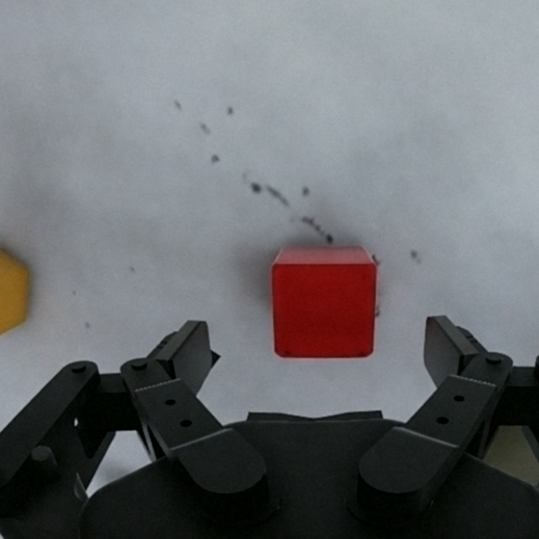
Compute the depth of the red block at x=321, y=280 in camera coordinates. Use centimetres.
16.5 cm

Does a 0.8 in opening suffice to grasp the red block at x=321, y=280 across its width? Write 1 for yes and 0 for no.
0

